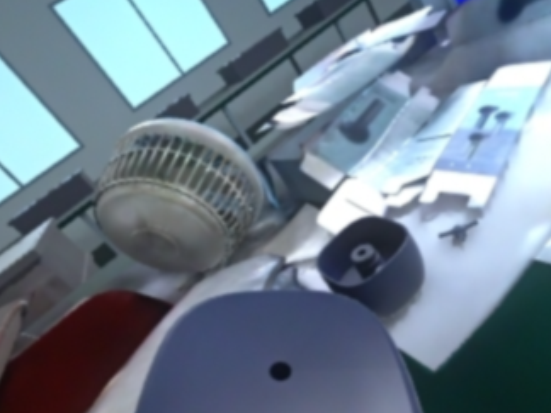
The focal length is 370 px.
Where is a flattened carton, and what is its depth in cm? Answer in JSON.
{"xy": [349, 72], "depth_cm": 60.6}
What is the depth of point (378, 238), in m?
0.395
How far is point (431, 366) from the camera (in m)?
0.279
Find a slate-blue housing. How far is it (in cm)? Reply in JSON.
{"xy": [393, 289], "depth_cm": 31.7}
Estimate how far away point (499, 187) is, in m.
0.390
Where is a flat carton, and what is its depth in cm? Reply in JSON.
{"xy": [475, 172], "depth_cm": 40.5}
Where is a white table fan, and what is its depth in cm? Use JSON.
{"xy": [165, 235], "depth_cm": 48.9}
